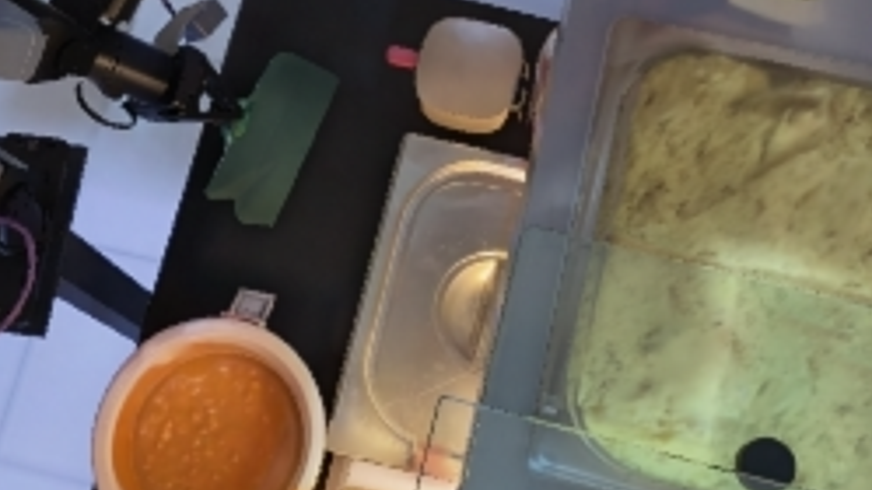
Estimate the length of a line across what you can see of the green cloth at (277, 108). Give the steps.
Physical size: about 17.9 cm
Edges: (234, 203), (301, 58)
Size in the image = sqrt((301 - 234)^2 + (203 - 58)^2) = 160 px
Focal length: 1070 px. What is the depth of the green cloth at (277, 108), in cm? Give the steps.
Distance from the camera = focal length * physical size / size in the image = 1070 * 17.9 / 160 = 119.7 cm
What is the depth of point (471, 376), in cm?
107.7
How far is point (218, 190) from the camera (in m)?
1.108
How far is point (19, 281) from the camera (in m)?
1.080
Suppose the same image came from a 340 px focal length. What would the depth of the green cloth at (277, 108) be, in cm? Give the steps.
Distance from the camera = focal length * physical size / size in the image = 340 * 17.9 / 160 = 38.0 cm
